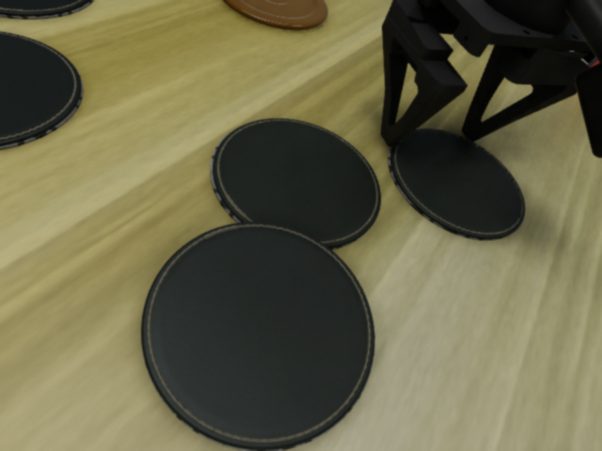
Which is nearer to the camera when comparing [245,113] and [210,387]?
[210,387]

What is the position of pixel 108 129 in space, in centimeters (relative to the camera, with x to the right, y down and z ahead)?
(-11.2, -5.6, 23.4)

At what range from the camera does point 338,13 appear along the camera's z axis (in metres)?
0.40

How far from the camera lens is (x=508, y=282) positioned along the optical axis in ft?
0.80

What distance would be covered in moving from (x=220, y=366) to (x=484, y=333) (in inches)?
5.57

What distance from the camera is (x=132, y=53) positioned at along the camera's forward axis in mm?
281

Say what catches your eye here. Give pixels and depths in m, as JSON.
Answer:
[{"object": "coaster", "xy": [466, 209], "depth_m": 0.267}]

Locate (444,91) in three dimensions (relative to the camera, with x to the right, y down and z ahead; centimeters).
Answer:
(7.7, -7.2, 21.6)

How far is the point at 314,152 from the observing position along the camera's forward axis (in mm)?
262

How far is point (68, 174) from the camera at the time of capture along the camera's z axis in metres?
0.21

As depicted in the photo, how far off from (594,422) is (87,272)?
25.5 centimetres

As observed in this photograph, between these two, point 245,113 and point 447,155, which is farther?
point 447,155

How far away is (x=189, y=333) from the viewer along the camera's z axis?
171 millimetres

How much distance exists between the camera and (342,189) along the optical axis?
0.815 ft

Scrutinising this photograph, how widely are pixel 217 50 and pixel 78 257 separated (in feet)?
0.65

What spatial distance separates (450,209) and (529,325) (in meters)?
0.08

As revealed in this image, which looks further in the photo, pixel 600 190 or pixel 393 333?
pixel 600 190

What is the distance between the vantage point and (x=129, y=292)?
18.0cm
